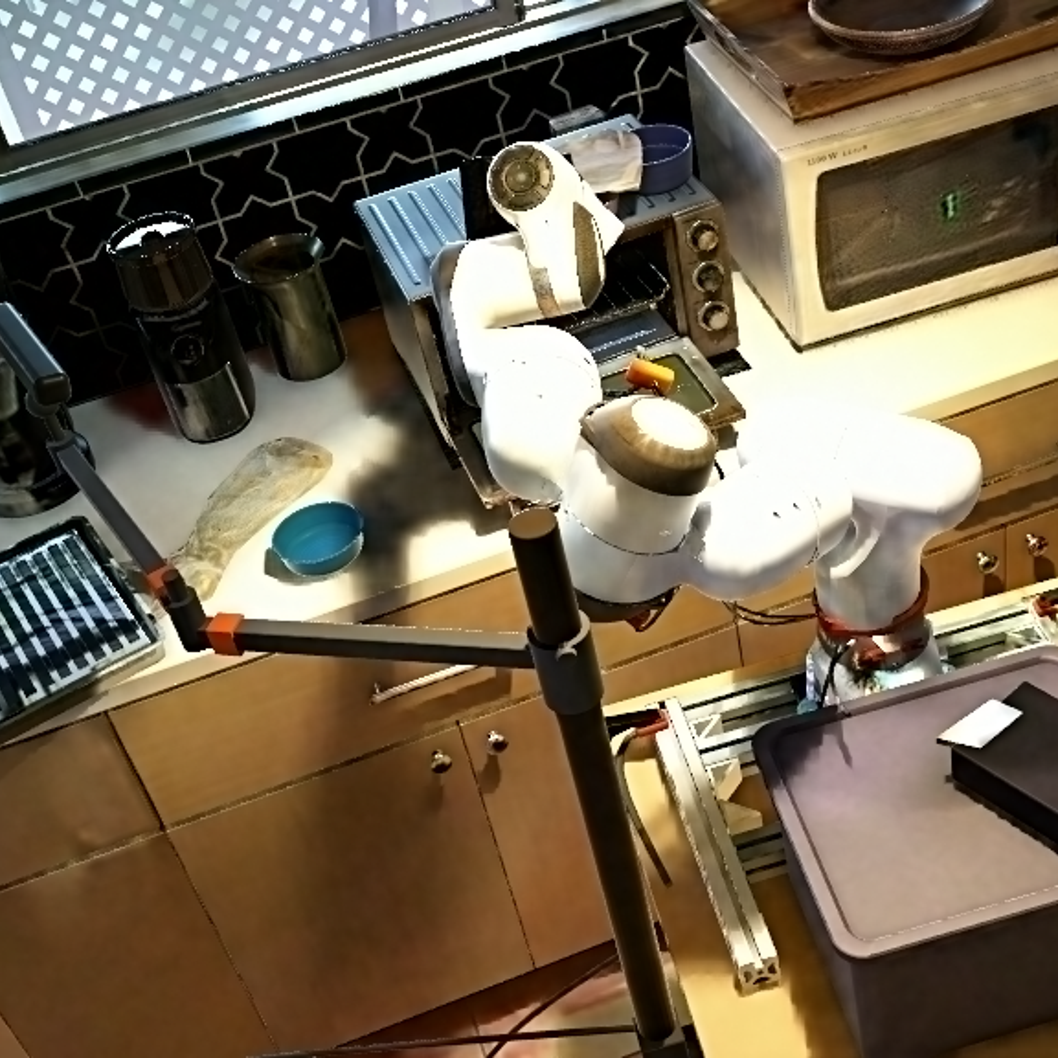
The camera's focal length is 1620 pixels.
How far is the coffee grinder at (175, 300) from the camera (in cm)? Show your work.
True size ≈ 32.5 cm
Edge pixels: (144, 216), (226, 438)
Size in the image = √((226 - 144)² + (438 - 216)²) = 237 px
Depth = focal length · true size / size in the image = 1620 · 32.5 / 237 = 222.2 cm
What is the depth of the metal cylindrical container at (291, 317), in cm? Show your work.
True size ≈ 21.2 cm
Edge pixels: (274, 237), (305, 381)
Size in the image = √((305 - 274)² + (381 - 237)²) = 147 px
Depth = focal length · true size / size in the image = 1620 · 21.2 / 147 = 233.6 cm
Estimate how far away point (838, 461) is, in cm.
159.1
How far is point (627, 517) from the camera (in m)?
1.360
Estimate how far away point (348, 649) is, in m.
1.328
